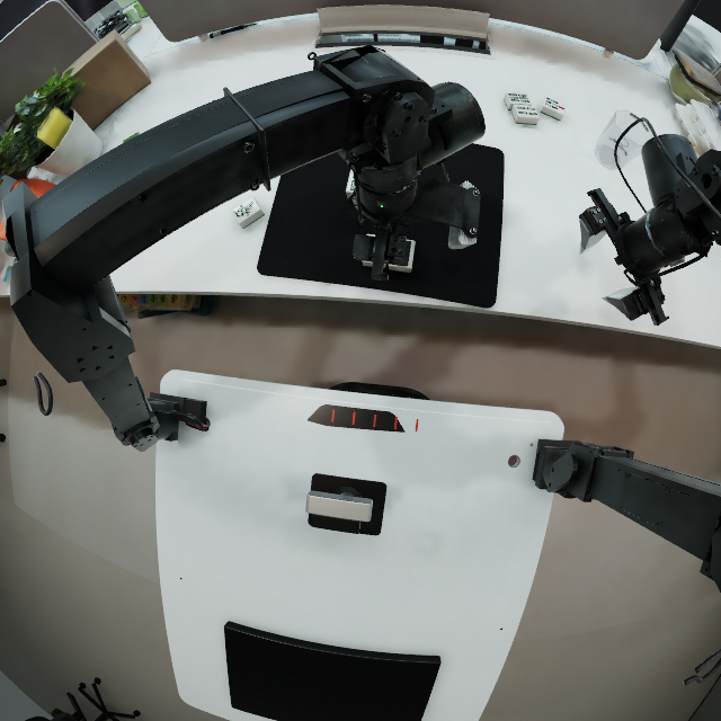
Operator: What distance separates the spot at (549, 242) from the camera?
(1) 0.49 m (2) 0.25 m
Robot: (1) 0.49 m
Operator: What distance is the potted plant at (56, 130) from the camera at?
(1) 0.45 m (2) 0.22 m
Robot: (1) 0.45 m
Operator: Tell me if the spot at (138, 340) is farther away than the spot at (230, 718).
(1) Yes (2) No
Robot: (1) Yes
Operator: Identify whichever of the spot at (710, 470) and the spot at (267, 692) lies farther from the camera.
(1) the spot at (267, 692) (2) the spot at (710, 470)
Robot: (2) the spot at (710, 470)
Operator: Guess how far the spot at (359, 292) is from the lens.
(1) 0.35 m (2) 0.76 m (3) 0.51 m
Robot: (3) 0.51 m
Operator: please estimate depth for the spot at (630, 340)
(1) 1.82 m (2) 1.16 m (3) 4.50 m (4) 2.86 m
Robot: (2) 1.16 m
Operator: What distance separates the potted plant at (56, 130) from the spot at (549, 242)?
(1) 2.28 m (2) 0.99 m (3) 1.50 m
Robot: (2) 0.99 m
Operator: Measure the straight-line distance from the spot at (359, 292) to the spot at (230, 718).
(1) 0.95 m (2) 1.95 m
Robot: (1) 0.95 m
